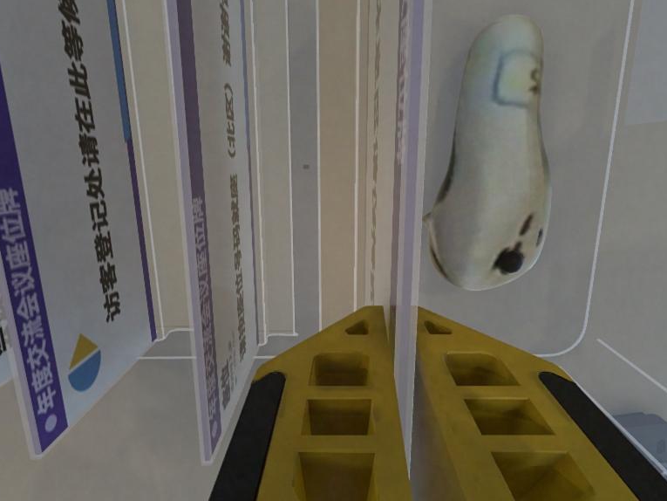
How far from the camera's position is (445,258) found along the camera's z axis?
0.198 meters

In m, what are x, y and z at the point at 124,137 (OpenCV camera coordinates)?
(-0.108, -0.059, 0.201)

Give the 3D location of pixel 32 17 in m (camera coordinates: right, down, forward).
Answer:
(-0.109, -0.084, 0.140)

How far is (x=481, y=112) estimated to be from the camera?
0.187 meters

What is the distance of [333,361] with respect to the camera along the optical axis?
7.9cm

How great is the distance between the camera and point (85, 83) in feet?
0.559

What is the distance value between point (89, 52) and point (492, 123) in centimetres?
18.7

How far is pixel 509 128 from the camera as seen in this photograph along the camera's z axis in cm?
18.4

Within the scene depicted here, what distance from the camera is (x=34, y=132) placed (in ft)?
0.461

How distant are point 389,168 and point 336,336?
4.1 cm

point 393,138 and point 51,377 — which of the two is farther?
point 51,377

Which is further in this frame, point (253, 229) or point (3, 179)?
point (253, 229)

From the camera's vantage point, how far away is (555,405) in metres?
0.063

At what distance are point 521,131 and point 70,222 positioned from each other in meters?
0.204

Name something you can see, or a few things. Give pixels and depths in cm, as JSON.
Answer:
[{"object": "clear name plate holder", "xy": [234, 34], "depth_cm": 17.6}]

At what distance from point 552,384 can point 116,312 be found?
0.191m

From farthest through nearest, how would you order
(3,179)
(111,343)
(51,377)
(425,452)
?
(111,343), (51,377), (3,179), (425,452)

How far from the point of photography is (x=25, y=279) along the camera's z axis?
0.136 m
